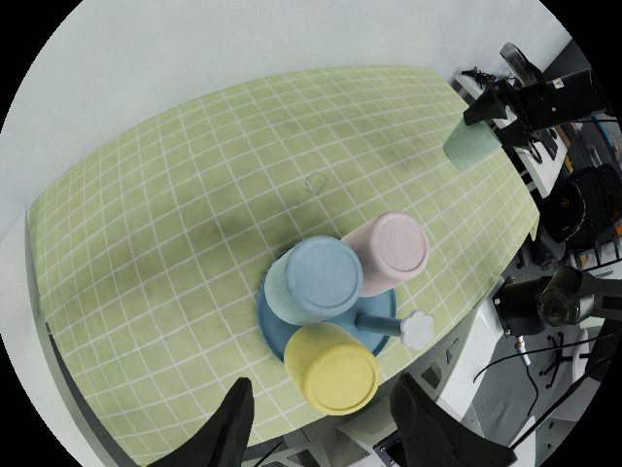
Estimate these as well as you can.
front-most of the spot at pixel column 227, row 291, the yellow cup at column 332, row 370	yellow cup at column 332, row 370
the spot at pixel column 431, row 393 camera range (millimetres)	339
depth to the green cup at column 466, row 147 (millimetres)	258
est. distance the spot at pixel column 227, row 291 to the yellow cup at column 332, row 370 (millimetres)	180
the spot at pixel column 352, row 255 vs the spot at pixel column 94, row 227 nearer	spot at pixel column 352, row 255
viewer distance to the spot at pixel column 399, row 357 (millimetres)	267
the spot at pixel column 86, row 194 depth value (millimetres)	265
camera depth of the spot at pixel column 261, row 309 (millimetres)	262
